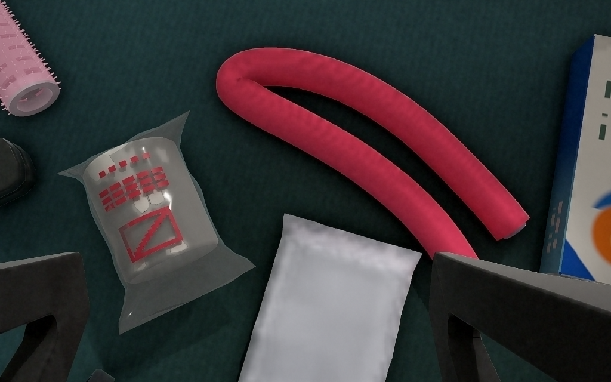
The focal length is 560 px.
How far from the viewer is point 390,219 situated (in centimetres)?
22.0

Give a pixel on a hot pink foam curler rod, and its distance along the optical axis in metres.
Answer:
(426, 132), 0.210 metres

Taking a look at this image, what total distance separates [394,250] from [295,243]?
3.8cm

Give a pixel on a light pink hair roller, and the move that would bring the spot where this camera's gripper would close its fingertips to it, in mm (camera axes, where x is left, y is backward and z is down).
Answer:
[26,68], offset (95, -95, -64)

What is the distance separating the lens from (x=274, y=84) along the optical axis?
0.22 m

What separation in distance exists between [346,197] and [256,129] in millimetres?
45

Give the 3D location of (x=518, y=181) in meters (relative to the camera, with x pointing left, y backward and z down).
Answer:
(-0.084, -0.222, -0.004)

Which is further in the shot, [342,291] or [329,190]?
[329,190]

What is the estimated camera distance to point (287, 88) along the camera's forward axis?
0.23m

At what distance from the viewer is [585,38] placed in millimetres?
233

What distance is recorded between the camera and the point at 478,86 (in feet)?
0.75

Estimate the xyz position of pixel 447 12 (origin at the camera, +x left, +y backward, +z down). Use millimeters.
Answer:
(-60, -235, -75)

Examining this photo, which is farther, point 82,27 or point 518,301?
point 82,27

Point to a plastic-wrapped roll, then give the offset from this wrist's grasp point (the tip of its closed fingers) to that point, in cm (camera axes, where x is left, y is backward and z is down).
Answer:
[141,237], offset (4.4, -6.7, -0.3)

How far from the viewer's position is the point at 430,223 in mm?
204

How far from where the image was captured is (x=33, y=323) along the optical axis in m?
0.10

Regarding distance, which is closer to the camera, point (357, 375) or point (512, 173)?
point (357, 375)

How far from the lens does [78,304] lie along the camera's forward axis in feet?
0.36

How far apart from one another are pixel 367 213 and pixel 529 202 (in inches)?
2.52

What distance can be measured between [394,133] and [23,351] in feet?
0.50

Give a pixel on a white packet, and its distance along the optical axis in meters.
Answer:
(341, 314), 0.198 meters
